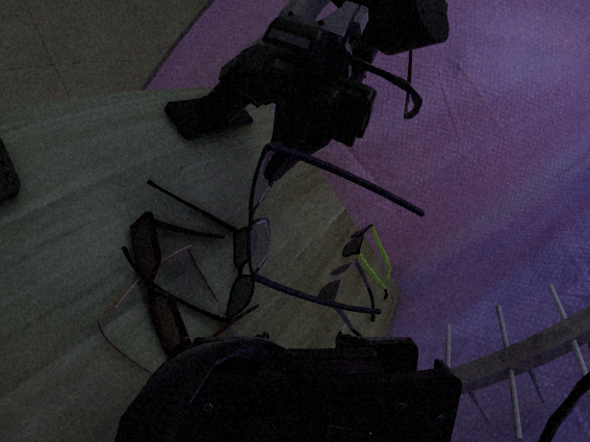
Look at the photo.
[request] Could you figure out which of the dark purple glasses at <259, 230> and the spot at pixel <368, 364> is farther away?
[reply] Farther: the dark purple glasses at <259, 230>
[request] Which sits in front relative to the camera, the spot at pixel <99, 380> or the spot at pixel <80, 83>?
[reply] It's the spot at pixel <99, 380>.
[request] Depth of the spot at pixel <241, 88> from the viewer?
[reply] I'd estimate 47.3 cm.
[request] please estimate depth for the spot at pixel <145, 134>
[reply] That's 42.2 cm.
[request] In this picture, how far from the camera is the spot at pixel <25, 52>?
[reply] That's 105.3 cm.
